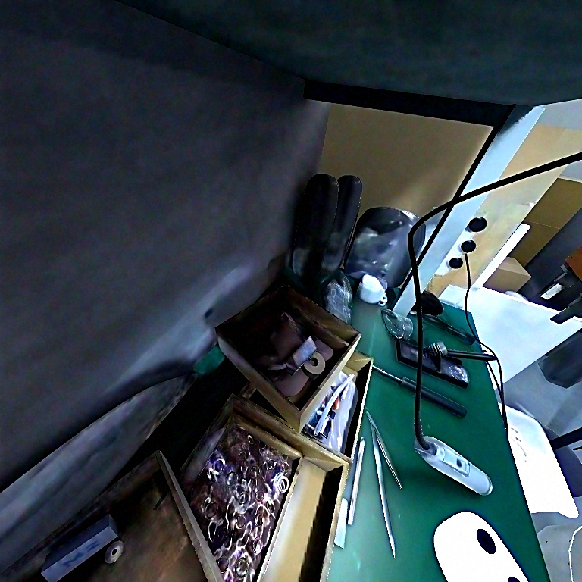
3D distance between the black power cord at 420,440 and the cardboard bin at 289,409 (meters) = 0.179
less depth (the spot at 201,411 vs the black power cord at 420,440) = black power cord at 420,440
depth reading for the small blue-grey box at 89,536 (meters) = 0.221
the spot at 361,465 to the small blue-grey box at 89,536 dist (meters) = 0.365
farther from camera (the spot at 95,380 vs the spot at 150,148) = spot at 95,380
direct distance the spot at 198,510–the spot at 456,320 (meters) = 0.803
